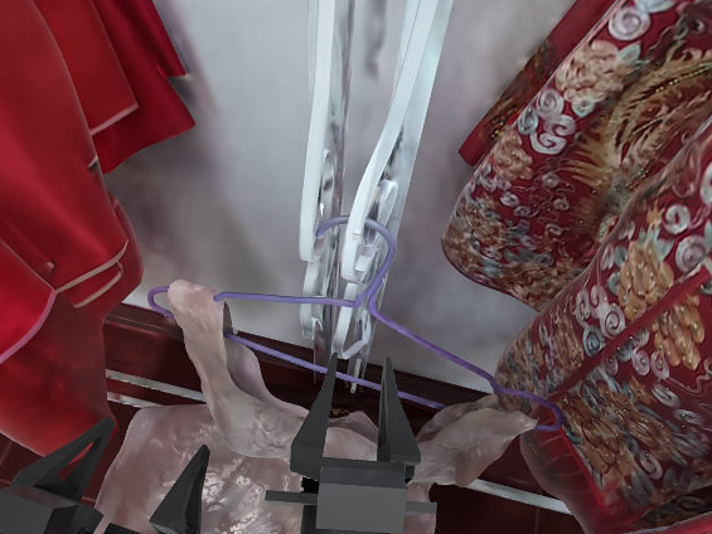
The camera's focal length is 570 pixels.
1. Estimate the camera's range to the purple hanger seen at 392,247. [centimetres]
36.6
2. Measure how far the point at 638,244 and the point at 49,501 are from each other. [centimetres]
41.4
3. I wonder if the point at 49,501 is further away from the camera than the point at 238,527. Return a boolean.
False
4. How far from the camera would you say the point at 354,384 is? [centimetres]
76.8
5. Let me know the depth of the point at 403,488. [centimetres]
27.0
